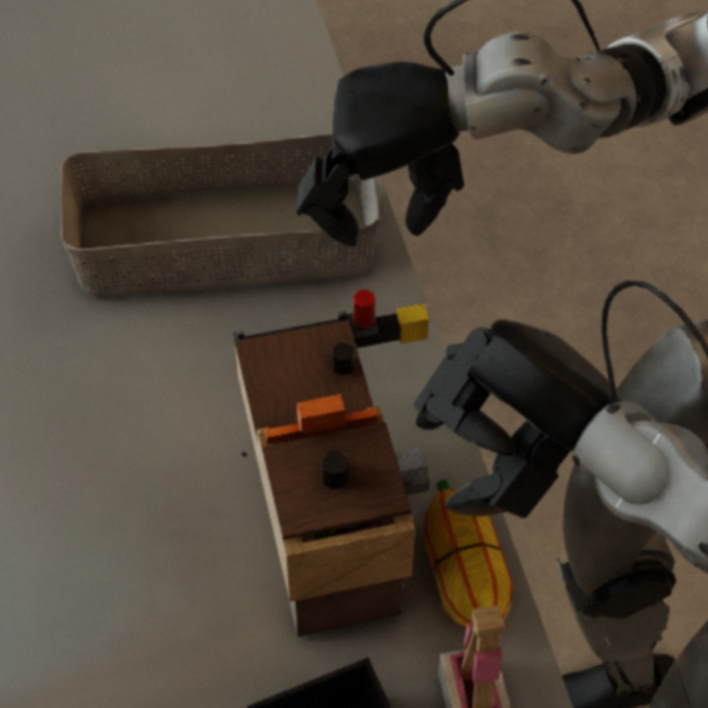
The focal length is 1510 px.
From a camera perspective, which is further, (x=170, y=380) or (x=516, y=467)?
(x=170, y=380)

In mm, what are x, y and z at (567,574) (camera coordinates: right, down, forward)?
(224, 232, 1584)

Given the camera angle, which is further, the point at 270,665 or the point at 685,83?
the point at 685,83

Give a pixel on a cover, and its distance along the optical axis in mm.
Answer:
(296,470), 935 mm

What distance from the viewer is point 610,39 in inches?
94.82

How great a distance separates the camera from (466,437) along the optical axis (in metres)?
0.867

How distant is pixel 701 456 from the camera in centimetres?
82.6

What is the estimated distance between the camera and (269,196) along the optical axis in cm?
123.6

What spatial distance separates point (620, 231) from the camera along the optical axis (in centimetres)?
218.1

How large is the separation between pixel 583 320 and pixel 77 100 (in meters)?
0.980

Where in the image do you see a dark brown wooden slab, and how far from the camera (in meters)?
(329, 367), 1.008 meters

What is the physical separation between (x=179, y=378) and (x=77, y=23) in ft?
1.313

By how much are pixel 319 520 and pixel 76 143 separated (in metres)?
0.500

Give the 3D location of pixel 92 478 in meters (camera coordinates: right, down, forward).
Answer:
(-0.188, 0.090, 1.087)

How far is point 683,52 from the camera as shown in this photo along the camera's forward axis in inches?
43.28

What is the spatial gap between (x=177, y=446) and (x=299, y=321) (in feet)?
0.464

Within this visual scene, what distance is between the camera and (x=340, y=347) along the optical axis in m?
0.995

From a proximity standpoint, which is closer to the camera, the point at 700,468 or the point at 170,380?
the point at 700,468

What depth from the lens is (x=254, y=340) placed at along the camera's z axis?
1020 millimetres

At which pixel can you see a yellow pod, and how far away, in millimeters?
[461,533], 1010 millimeters
